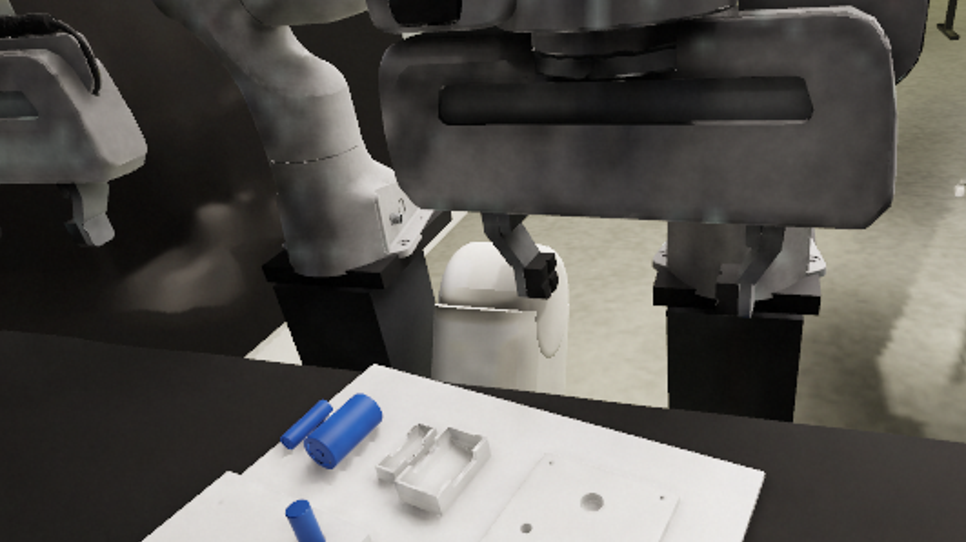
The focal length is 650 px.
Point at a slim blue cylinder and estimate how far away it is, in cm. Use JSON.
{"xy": [322, 406], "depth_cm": 57.7}
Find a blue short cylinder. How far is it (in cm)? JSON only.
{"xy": [310, 526], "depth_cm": 43.3}
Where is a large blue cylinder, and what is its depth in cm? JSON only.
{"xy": [361, 424], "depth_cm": 53.7}
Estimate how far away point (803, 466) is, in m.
0.49
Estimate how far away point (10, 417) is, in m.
0.64
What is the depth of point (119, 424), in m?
0.61
